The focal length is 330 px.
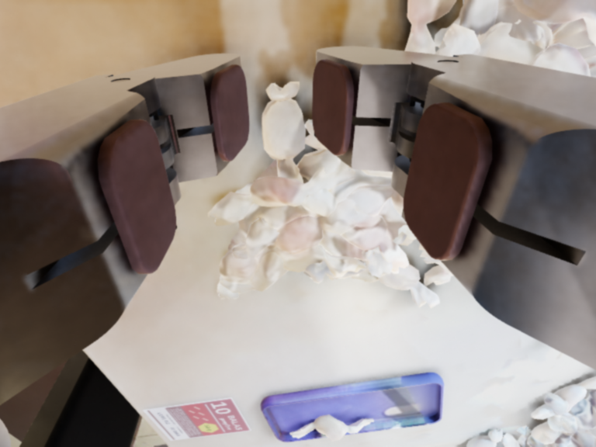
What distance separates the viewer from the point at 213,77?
0.102 meters

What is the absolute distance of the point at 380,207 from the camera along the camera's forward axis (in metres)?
0.186

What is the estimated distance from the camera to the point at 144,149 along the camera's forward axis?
6.4 cm

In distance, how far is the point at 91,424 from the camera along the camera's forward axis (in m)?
0.532

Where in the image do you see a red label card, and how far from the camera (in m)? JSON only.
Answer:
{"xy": [190, 424], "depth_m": 0.329}

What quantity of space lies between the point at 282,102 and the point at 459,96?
0.324 ft

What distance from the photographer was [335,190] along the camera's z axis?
18.2 centimetres

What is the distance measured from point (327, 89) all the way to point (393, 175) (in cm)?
3.9

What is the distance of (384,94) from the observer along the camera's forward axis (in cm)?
10.1

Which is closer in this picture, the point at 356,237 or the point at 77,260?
the point at 77,260

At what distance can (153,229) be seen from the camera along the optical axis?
6.7cm

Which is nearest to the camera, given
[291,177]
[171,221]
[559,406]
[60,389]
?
[171,221]

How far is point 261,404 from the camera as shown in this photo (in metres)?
0.305

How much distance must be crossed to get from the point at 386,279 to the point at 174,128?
0.165 meters

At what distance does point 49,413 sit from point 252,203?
0.644 metres

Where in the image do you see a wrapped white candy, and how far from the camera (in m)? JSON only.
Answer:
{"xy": [284, 120], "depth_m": 0.154}

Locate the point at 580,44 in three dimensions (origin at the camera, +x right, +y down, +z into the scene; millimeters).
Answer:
(119, -76, 151)

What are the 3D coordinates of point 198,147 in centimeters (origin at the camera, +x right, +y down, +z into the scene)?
(-3.3, -2.5, 10.5)
